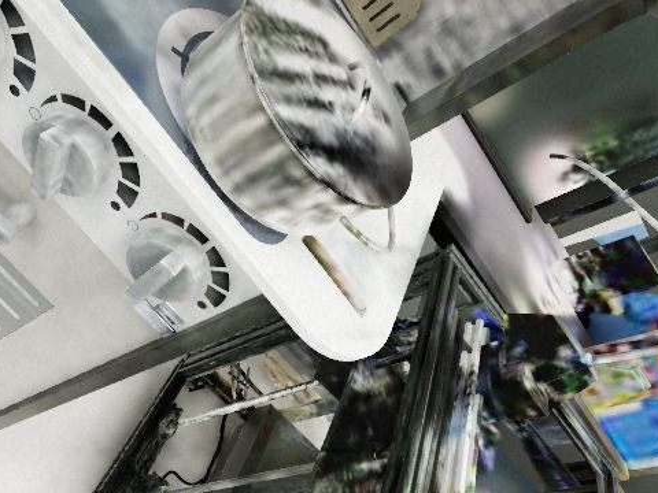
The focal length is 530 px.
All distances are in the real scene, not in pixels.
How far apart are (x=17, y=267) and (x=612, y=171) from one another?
0.716m

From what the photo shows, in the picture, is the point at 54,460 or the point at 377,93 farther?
the point at 54,460

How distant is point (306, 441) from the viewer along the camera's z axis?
0.842m

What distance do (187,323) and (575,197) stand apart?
26.17 inches

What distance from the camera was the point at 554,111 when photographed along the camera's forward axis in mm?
707

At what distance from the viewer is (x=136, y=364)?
0.347 m

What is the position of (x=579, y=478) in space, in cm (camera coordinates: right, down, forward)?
(32.3, 30.0, 67.6)

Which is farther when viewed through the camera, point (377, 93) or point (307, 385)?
point (307, 385)

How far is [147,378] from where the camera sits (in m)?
0.765

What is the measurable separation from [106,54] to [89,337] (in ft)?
0.684

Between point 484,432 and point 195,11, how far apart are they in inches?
20.49

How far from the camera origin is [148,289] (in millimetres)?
274

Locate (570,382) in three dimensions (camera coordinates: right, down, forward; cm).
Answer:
(22.2, 12.5, 48.1)

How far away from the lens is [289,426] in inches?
32.56

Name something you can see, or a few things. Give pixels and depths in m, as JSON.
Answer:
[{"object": "slotted spatula", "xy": [374, 36], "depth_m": 0.434}, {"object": "steel pot", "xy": [228, 126], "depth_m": 0.225}, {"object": "hob knob", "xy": [156, 251], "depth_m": 0.272}]

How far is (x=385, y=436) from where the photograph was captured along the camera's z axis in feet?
1.599

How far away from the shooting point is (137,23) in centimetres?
25.0

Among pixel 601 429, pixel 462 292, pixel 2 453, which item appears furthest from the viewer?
pixel 601 429
